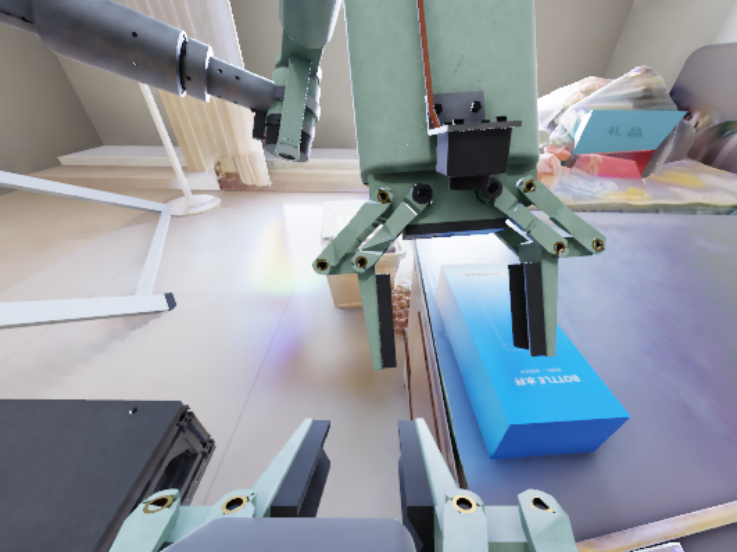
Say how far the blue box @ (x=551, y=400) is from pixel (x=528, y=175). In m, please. around 0.142 meters
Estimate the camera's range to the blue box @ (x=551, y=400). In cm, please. around 17.4 centimeters
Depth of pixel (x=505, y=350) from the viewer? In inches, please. around 8.2 inches
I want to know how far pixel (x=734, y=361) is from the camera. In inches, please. around 9.8 inches
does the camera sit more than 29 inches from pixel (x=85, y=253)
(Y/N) Y
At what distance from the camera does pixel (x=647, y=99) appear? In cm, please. around 94.5 centimeters
